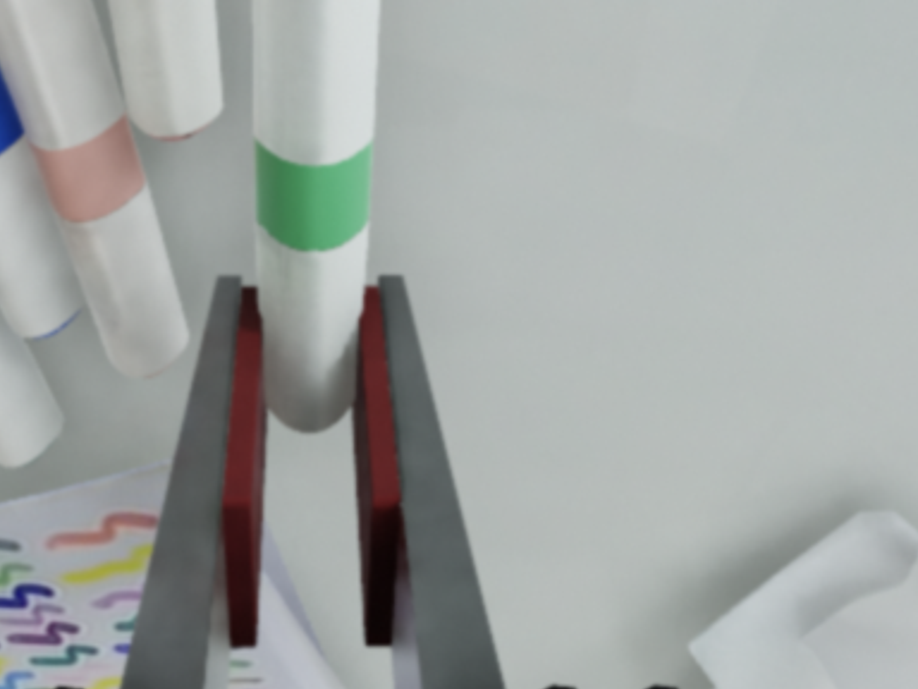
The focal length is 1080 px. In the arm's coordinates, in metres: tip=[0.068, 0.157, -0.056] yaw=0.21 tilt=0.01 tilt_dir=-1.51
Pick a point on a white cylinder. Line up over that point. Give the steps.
White cylinder: at (17, 388)
Where the gripper would land: (309, 271)
Offset right in the image ≈ -0.046 m
Offset up in the image ≈ -0.015 m
Image right, in the arm's axes = (cos(yaw), sin(yaw)) = (cos(0.21), sin(0.21)) = (0.978, 0.208)
Image up, in the arm's axes = (-sin(yaw), cos(yaw)) = (-0.208, 0.978)
Move = offset right × image right + offset up × image up = -0.046 × (0.978, 0.208) + (-0.015) × (-0.208, 0.978) = (-0.042, -0.024) m
Target = tip + move = (0.068, 0.157) + (-0.042, -0.024) = (0.026, 0.133) m
Length of the move = √((-0.042)² + (-0.024)²) = 0.048 m
Lined up before moving (within 0.02 m)? 0.048 ≥ 0.02, so no
